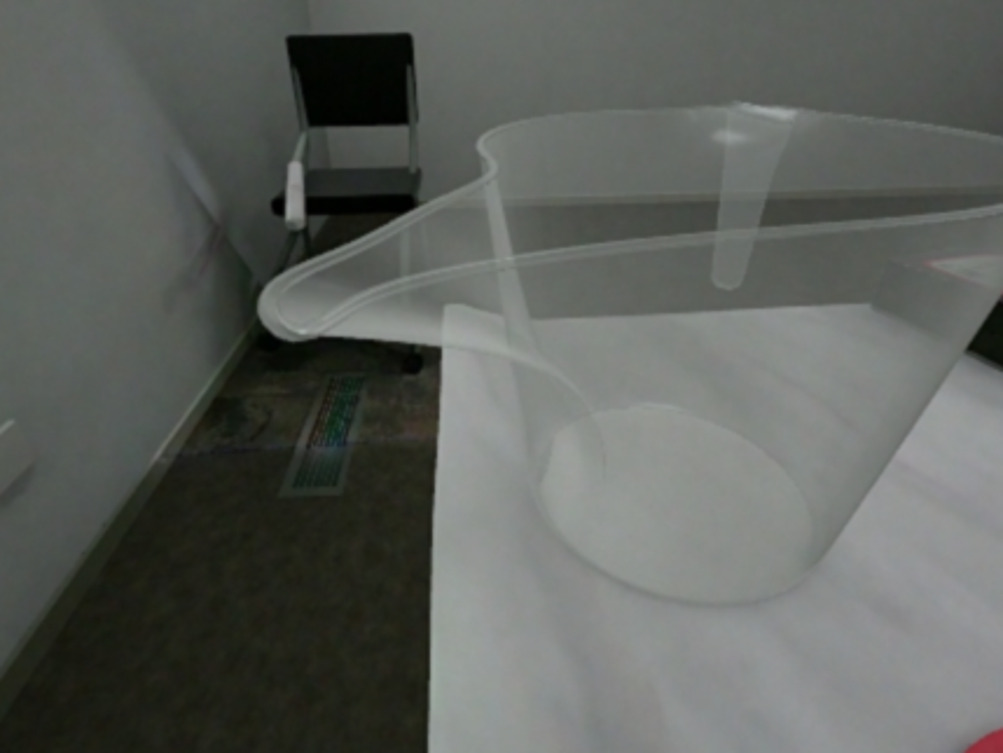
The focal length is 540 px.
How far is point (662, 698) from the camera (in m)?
0.154
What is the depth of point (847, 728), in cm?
14.6
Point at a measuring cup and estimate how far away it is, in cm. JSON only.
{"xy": [772, 256], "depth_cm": 8.9}
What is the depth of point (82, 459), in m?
1.008
